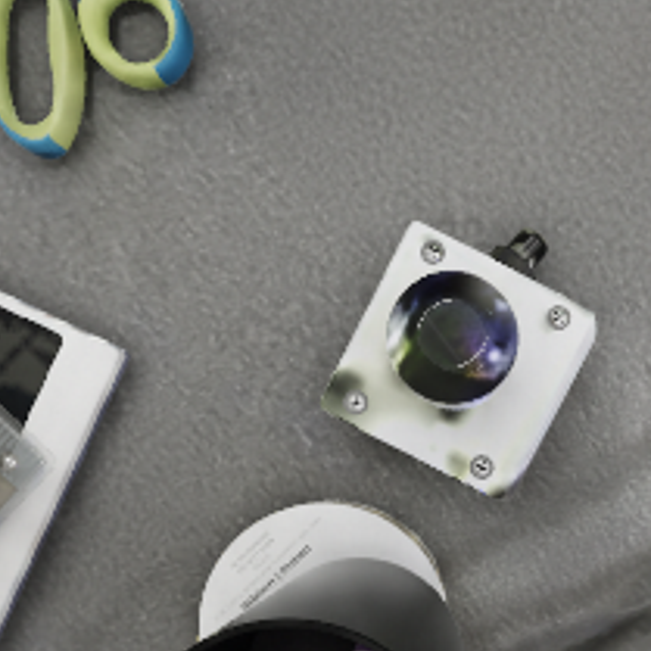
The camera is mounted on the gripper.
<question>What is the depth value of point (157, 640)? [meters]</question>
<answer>Somewhere near 0.275 meters.</answer>
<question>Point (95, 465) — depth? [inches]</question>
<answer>It's about 11.6 inches away.</answer>
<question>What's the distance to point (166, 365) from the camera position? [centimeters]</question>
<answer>I'd say 29.6 centimeters.</answer>
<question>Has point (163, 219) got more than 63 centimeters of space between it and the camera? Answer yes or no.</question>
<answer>no</answer>
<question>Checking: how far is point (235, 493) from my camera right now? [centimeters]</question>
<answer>Somewhere near 27.9 centimeters.</answer>
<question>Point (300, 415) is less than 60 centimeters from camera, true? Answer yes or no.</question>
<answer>yes</answer>
